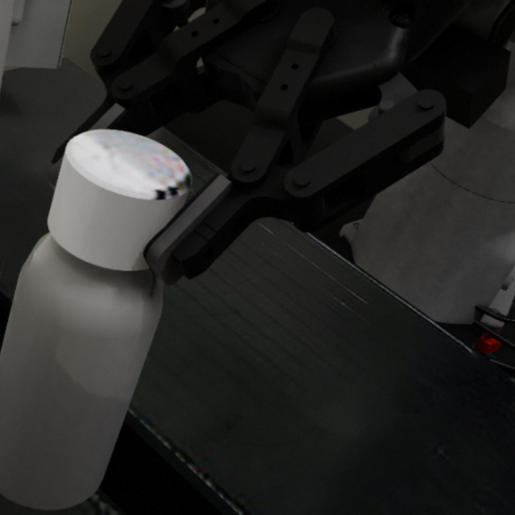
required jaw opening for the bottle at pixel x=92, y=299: 0.052 metres
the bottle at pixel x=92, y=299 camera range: 0.321 metres
